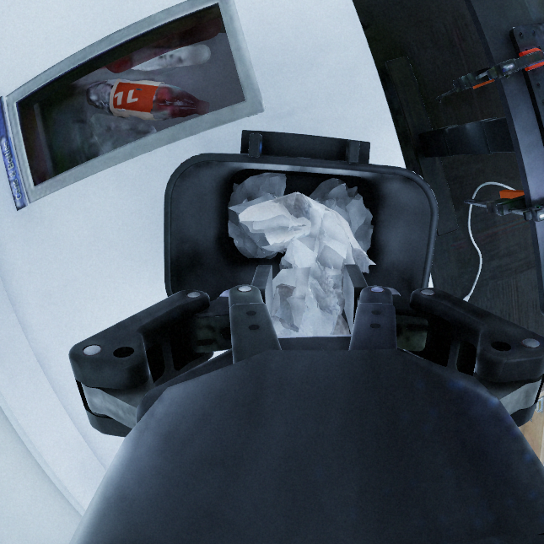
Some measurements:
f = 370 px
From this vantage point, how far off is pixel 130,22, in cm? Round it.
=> ~35 cm
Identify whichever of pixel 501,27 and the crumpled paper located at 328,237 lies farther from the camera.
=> pixel 501,27
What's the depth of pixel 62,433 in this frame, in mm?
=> ~505 mm
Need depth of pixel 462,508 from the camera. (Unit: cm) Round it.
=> ~2 cm
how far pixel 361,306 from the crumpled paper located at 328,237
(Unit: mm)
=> ~70 mm
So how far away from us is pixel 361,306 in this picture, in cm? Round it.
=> ~11 cm
